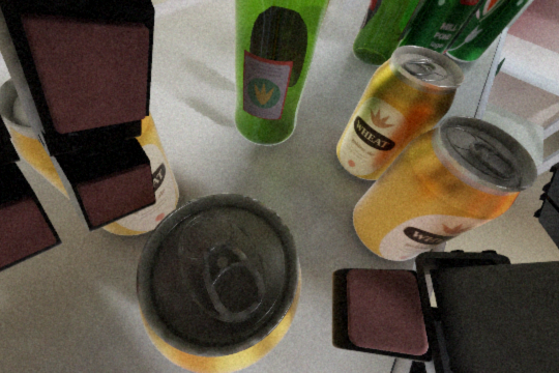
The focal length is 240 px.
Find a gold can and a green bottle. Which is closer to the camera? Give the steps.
Gold can: pixel (203, 264), depth ~ 8.2 cm
Green bottle: pixel (263, 41), depth ~ 17.3 cm
Comparison: 8.2 < 17.3
Closer: gold can
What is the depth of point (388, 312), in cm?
7.0
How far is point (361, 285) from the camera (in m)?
0.076
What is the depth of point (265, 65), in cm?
18.6
